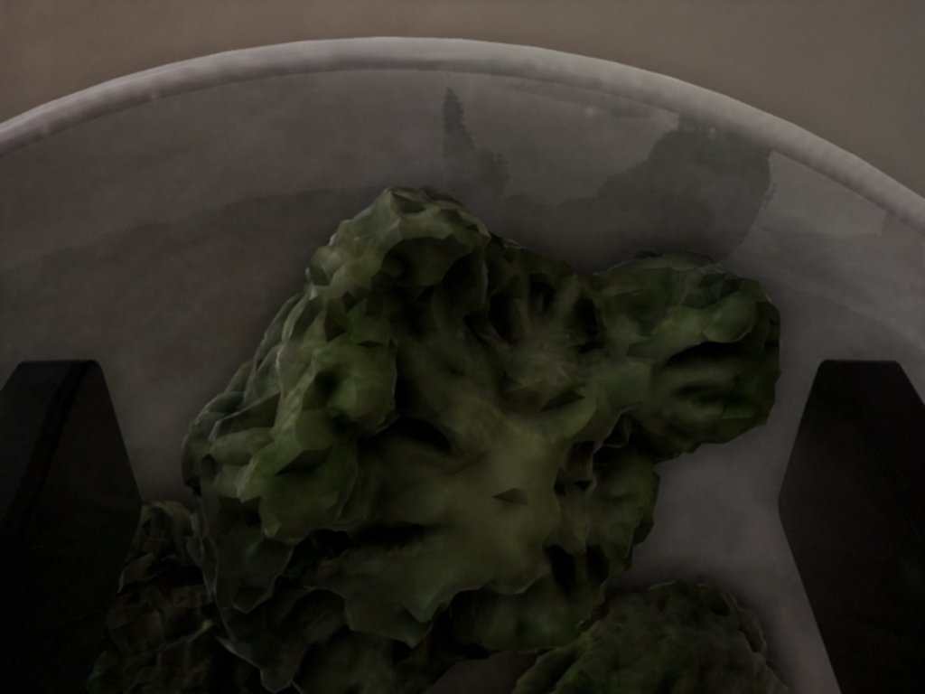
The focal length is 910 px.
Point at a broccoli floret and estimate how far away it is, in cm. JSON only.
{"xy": [389, 473], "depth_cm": 8.9}
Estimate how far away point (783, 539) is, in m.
0.133
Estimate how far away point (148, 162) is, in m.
0.097
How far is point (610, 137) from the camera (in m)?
0.095
